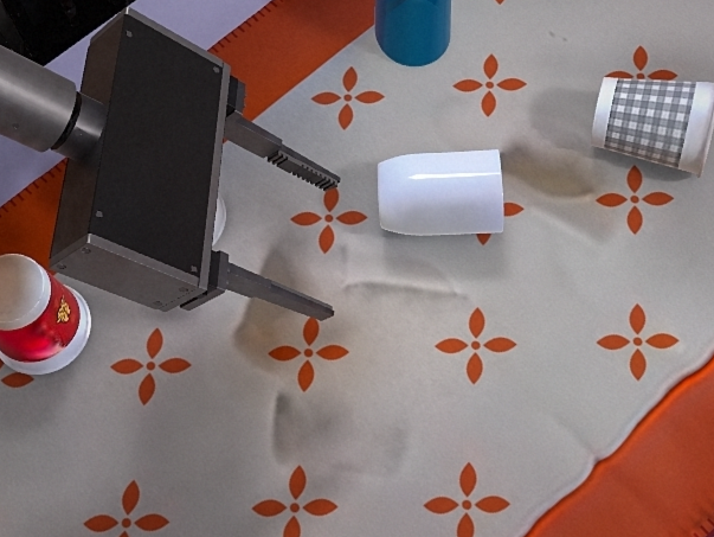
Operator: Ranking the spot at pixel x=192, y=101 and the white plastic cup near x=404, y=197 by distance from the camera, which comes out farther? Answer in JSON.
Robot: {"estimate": "white plastic cup near x=404, y=197"}
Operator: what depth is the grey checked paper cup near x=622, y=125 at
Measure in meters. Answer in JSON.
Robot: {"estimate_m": 0.812}
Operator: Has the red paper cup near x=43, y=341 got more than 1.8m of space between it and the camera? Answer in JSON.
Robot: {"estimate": false}
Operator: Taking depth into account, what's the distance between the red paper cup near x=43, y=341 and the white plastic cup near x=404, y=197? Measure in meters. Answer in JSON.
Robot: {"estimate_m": 0.279}
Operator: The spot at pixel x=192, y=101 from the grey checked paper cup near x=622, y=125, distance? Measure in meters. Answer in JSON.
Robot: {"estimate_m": 0.340}
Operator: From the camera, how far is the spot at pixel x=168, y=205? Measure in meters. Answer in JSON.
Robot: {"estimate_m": 0.610}
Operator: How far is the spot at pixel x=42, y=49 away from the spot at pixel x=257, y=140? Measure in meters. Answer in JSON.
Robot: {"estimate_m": 0.762}
